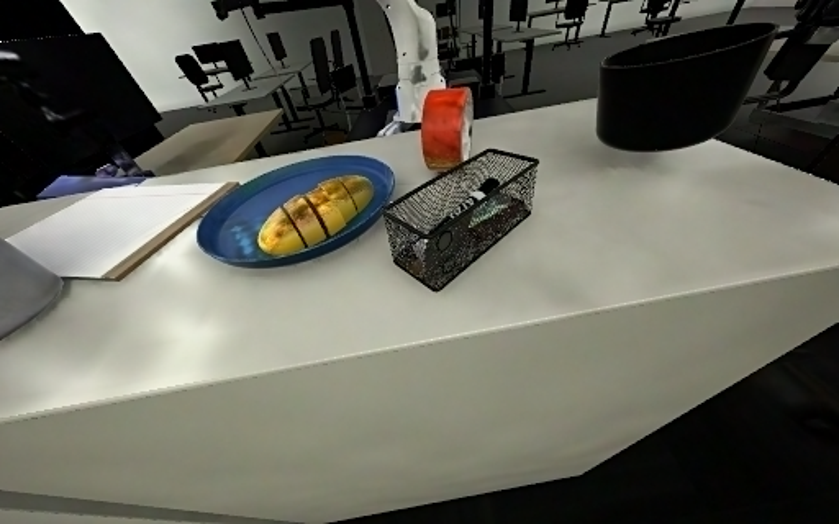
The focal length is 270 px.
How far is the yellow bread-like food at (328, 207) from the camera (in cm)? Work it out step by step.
Actual size: about 14.5 cm
Opposite edges: (258, 245), (371, 185)
Size in the image = sqrt((371 - 258)^2 + (245 - 185)^2) = 128 px
Depth = focal length * actual size / size in the image = 270 * 14.5 / 128 = 30.6 cm
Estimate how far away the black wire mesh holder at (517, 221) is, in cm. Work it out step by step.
Actual size: about 16.5 cm
Opposite edges: (395, 263), (522, 155)
Size in the image = sqrt((522 - 395)^2 + (263 - 155)^2) = 167 px
Depth = focal length * actual size / size in the image = 270 * 16.5 / 167 = 26.7 cm
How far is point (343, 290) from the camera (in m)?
0.245
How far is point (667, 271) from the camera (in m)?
0.215
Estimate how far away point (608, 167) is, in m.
0.340
